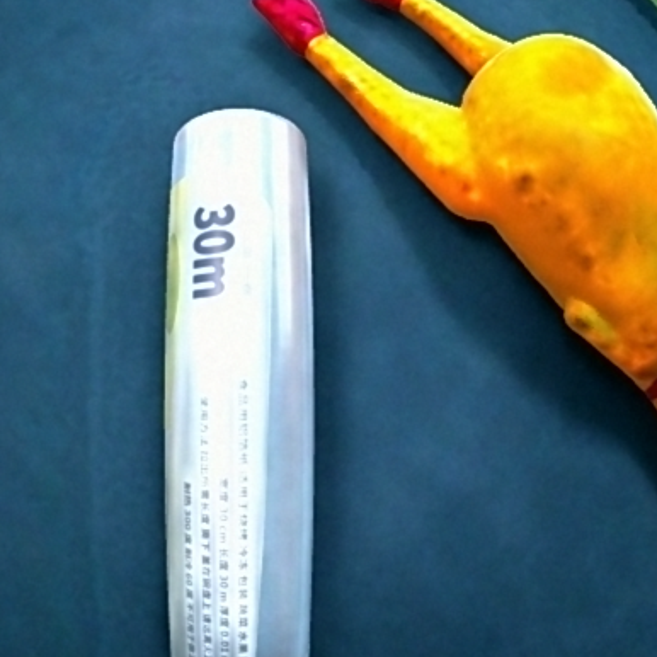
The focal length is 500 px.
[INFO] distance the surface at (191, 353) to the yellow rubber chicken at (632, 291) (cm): 12
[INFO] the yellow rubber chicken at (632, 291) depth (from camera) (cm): 12
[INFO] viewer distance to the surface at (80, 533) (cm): 13
